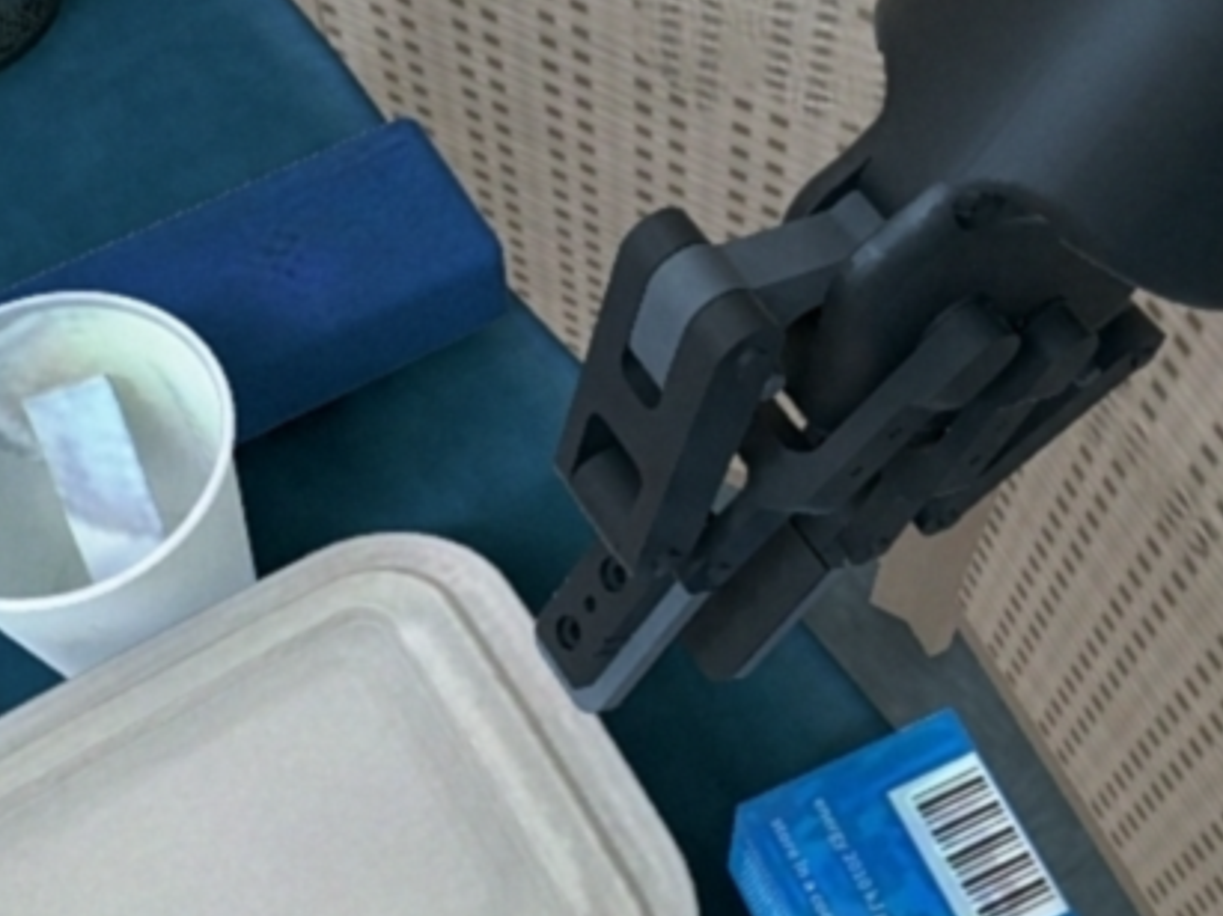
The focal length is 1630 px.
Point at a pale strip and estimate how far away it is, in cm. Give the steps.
Location: (69, 429)
Opposite edges: (56, 490), (139, 458)
Span in pixels = √((139 - 56)² + (490 - 458)²) = 89 px
Real span ≈ 2.0 cm
Distance from the camera = focal length × real span / span in pixels = 1630 × 2.0 / 89 = 36.6 cm
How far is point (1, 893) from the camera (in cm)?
32.1
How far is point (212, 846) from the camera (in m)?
0.325
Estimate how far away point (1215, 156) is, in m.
0.211
